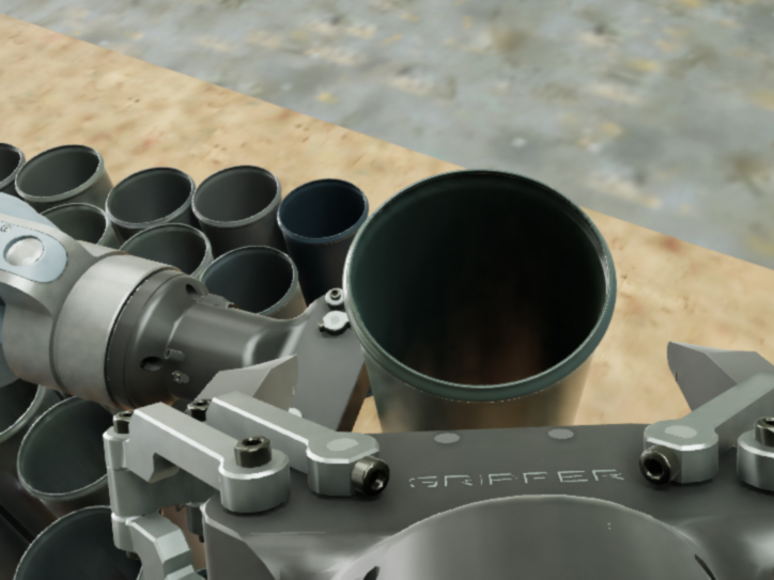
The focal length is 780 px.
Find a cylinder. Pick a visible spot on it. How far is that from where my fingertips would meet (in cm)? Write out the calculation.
Where the fingertips would meet: at (478, 346), depth: about 23.3 cm
Cylinder: at (536, 280), depth: about 32.0 cm
Forward = object depth - fingertip depth = 32.0 - 23.3 = 8.7 cm
Right of the fingertips: about 2.7 cm
Down from the fingertips: about -1.5 cm
Total distance = sqrt(forward^2 + right^2 + down^2) = sqrt(8.7^2 + 2.7^2 + (-1.5)^2) = 9.2 cm
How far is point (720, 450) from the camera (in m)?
0.125
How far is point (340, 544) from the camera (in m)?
0.103
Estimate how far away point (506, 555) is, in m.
0.078
